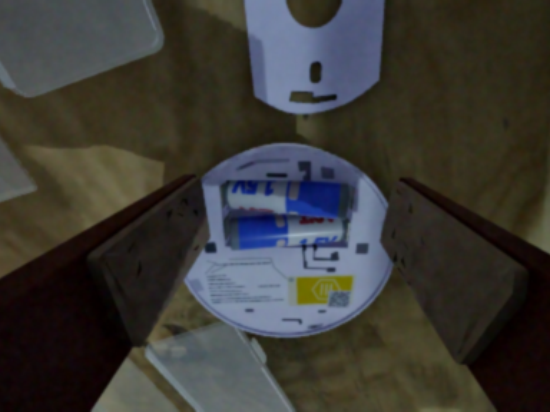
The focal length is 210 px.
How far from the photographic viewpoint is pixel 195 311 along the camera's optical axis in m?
0.161

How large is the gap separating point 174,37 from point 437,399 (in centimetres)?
33.4

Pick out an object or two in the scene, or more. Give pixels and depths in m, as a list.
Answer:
- blue-white battery (251,229): 0.082 m
- white cover plate (353,65): 0.099 m

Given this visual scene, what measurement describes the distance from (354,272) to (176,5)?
0.470 feet

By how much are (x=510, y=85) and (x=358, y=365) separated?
0.214 meters

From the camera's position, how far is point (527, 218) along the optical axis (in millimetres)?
123

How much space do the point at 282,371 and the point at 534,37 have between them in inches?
10.37

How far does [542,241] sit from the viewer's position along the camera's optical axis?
12.8 centimetres

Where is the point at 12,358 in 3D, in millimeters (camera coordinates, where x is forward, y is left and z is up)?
(25, 29, -17)

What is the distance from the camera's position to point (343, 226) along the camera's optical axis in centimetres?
8.9

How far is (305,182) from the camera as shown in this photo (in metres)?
0.081

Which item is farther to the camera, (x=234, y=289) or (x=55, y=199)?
(x=55, y=199)

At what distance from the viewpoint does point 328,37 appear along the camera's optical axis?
9.5cm

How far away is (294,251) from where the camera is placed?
0.306 feet

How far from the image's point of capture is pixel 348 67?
0.099m

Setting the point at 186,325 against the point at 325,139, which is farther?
the point at 186,325

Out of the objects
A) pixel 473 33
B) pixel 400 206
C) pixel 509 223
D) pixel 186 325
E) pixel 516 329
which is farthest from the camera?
pixel 186 325

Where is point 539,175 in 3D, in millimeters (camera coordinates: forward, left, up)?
(114, -150, 17)
